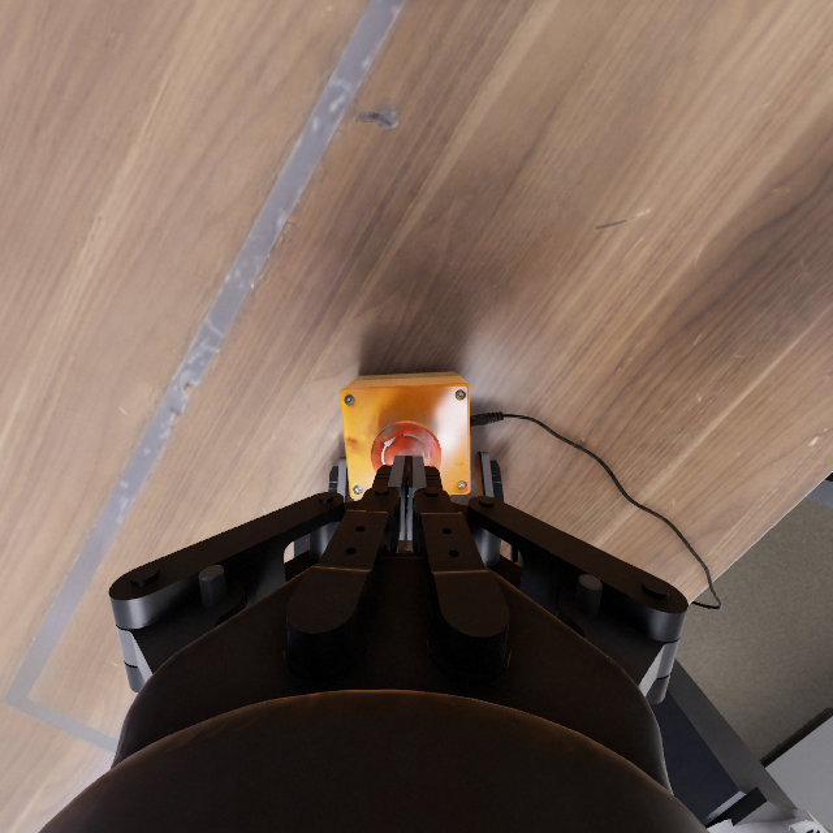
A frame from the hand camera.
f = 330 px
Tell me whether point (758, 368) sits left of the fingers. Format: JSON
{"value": false}
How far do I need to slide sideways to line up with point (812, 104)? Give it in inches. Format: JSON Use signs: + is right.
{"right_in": 10.3}
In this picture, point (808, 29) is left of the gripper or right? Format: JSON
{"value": "right"}
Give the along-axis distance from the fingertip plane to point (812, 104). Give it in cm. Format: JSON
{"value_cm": 11.3}
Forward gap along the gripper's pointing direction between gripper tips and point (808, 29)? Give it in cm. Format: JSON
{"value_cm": 11.3}
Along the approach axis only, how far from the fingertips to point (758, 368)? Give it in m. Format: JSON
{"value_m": 0.113}
